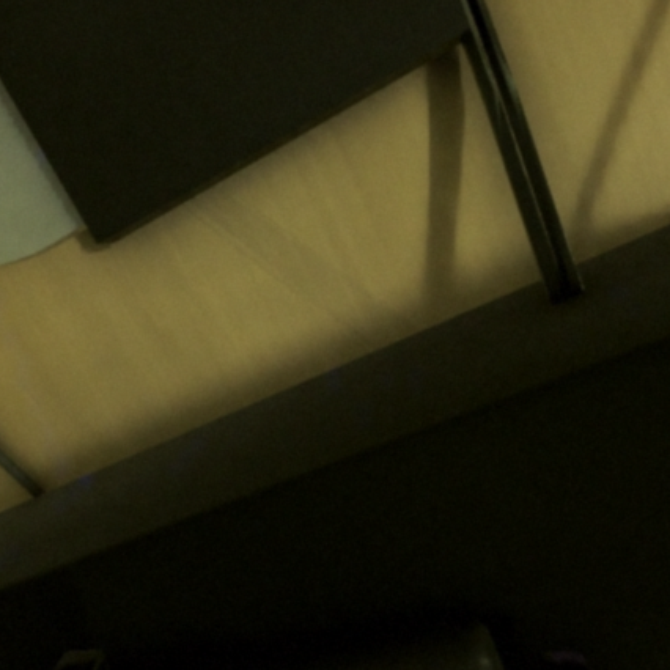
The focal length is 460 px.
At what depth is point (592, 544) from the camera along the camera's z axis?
0.093 meters

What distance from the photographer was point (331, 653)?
4.07 inches

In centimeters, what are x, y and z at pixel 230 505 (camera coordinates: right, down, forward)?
(-2.4, 4.0, 10.5)

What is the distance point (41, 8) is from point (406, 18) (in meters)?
0.117

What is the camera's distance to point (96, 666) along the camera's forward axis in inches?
3.31

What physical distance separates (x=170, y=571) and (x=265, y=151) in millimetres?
130

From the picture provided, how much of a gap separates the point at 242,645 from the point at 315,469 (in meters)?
0.052

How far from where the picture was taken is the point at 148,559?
109 mm

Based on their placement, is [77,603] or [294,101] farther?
[294,101]

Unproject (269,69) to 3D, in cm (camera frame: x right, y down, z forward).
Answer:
(-2.1, -8.3, 14.6)

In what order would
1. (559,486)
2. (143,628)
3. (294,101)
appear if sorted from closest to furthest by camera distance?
(559,486)
(143,628)
(294,101)

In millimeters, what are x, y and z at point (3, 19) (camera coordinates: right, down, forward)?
(-108, -103, 152)

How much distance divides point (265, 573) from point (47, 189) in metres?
0.162

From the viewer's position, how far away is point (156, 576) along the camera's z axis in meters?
0.110

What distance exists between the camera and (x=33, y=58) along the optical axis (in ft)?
0.504

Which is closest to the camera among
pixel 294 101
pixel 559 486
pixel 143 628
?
pixel 559 486

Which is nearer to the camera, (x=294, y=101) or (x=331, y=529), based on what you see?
(x=331, y=529)

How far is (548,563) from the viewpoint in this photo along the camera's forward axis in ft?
0.313

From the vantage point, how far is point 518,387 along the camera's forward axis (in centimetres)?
9.4

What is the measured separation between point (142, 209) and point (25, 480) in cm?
14.8

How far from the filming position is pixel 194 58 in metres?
0.148

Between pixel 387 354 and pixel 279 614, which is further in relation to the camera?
pixel 387 354
